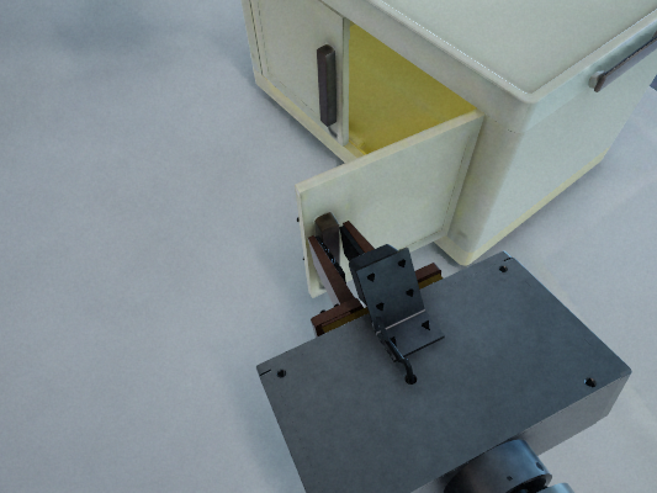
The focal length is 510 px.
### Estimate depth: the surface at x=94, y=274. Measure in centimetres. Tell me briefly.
Depth: 44.5 centimetres.

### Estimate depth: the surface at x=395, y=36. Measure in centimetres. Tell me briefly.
Depth: 32.9 centimetres.

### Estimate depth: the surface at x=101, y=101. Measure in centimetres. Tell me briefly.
Depth: 56.2 centimetres.

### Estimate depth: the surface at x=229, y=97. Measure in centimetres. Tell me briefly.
Depth: 55.8 centimetres.

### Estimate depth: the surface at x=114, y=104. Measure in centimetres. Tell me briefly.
Depth: 55.9 centimetres.

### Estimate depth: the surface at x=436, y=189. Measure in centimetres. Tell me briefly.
Depth: 35.0 centimetres.

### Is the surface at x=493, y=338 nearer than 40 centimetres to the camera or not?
Yes.

